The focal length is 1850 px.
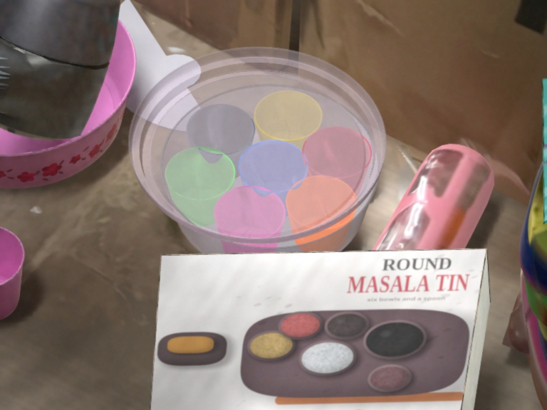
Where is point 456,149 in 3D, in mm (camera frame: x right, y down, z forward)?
(184, -56, 1864)

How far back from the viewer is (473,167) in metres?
1.851

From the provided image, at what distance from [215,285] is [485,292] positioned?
0.827ft

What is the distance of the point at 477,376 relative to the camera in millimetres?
1658

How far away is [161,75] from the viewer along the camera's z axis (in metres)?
2.033

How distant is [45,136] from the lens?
4.224 feet

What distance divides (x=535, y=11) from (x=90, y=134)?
473 mm

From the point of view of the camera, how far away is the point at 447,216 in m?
1.809

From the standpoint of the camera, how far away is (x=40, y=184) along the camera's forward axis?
192.1 cm

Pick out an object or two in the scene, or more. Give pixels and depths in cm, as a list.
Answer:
- clear round lid (206, 196): 184.7 cm
- pink bottle (436, 201): 181.6 cm

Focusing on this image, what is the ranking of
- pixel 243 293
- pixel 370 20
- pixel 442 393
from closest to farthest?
pixel 442 393 → pixel 243 293 → pixel 370 20

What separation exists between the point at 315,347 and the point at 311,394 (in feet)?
0.168

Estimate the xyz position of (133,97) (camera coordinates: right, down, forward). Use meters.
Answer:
(-0.152, -0.117, 2.012)

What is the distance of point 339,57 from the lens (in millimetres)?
1945

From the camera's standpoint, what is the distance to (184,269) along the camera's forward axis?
175.6cm

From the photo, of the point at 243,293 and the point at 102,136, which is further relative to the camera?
the point at 102,136

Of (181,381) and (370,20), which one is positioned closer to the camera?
(181,381)

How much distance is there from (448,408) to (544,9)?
397 millimetres
